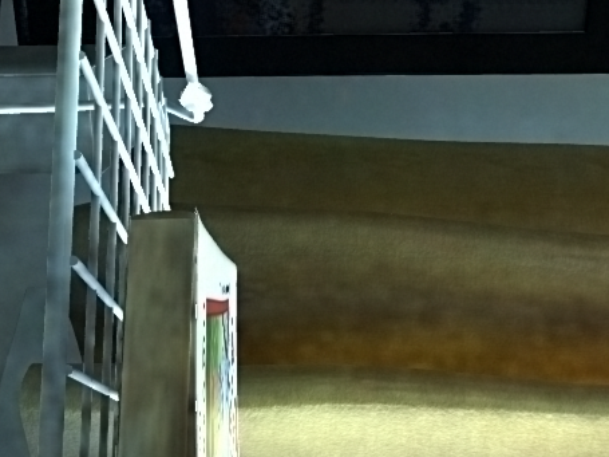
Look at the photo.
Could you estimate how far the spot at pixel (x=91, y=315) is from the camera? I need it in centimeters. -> 23.5cm
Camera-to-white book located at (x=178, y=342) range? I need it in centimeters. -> 12.5cm
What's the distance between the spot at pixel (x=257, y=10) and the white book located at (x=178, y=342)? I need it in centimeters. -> 82.2cm
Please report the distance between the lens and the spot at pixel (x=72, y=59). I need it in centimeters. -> 22.1cm
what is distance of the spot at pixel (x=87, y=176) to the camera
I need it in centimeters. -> 22.8cm
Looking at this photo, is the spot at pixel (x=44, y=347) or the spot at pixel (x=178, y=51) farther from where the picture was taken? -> The spot at pixel (x=178, y=51)
